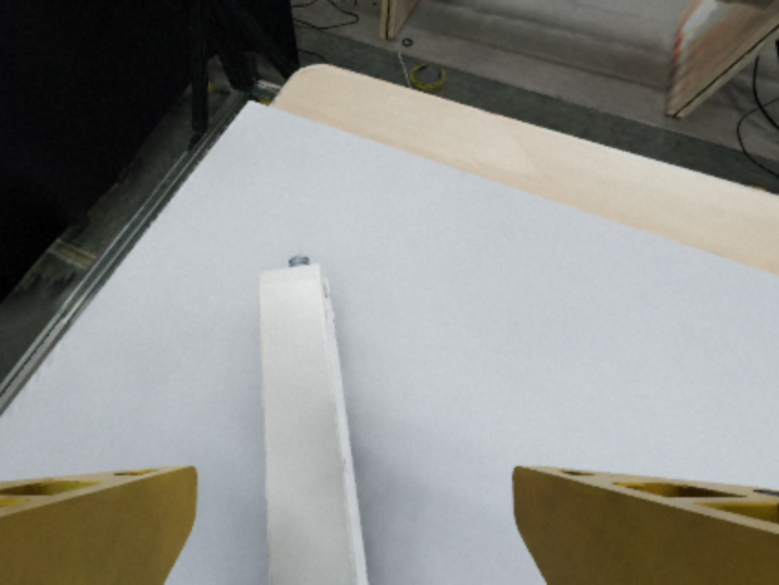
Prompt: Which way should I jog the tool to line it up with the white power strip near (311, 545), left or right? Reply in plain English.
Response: I'd say left.

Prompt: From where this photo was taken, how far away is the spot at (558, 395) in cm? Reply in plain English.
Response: I'd estimate 16.6 centimeters.

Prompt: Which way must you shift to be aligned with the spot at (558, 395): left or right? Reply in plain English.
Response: Hmm, right.

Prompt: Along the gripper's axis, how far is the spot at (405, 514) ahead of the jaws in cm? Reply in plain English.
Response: 8.6 centimeters.

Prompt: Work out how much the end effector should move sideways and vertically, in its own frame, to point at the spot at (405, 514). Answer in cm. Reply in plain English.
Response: The gripper should go 2.8 centimeters right and 6.7 centimeters down.

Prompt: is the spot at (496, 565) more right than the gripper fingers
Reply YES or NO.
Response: YES

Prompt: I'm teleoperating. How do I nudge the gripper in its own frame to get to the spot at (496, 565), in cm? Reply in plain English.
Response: The TCP reaches the spot at (496, 565) after a tool-frame translation of 7.3 centimeters right, 8.7 centimeters down and 7.9 centimeters forward.

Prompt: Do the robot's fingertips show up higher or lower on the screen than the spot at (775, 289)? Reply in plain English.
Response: The robot's fingertips are lower in the picture.

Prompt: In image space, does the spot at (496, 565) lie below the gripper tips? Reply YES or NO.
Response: YES.

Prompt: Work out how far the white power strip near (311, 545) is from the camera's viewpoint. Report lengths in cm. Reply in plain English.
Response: Maybe 8.8 centimeters.

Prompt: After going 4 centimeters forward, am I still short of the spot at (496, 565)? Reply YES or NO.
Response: YES

